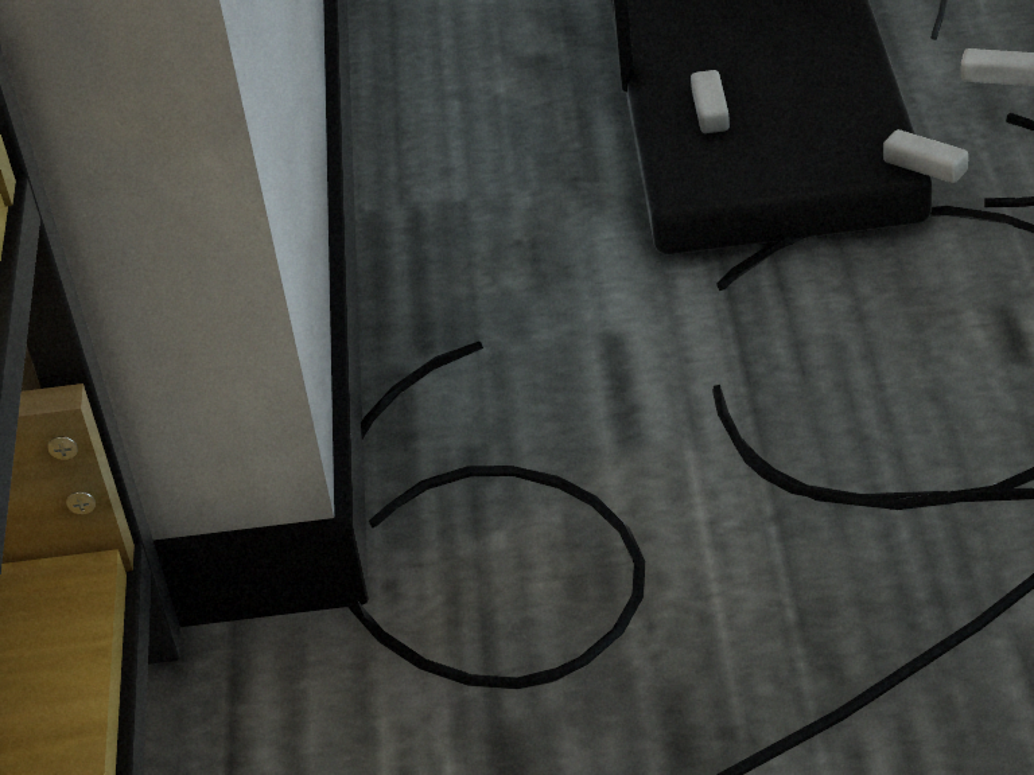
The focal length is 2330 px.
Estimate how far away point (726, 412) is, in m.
1.149
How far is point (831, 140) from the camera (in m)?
1.263
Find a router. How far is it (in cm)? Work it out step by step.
Location: (735, 90)
Edges: (633, 128), (901, 94)
Span in the image = √((901 - 633)² + (128 - 94)²) = 270 px
Actual span ≈ 15.0 cm
Distance from the camera = focal length × actual span / span in the image = 2330 × 15.0 / 270 = 129.4 cm
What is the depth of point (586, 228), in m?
1.281
